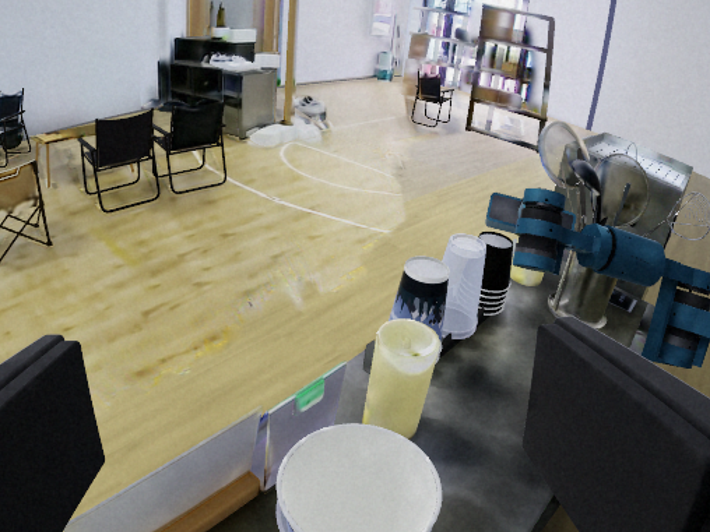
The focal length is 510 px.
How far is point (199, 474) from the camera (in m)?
0.45
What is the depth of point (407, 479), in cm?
29.6
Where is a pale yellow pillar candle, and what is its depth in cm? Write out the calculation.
Position in the image: (394, 365)
Opposite edges: (372, 369), (429, 384)
Size in the image = √((429 - 372)² + (384 - 369)²) = 59 px
Real size ≈ 6.9 cm
Distance = focal length × real size / size in the image = 510 × 6.9 / 59 = 59.6 cm
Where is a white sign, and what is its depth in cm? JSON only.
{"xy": [185, 490], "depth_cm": 44.8}
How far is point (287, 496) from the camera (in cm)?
27.9
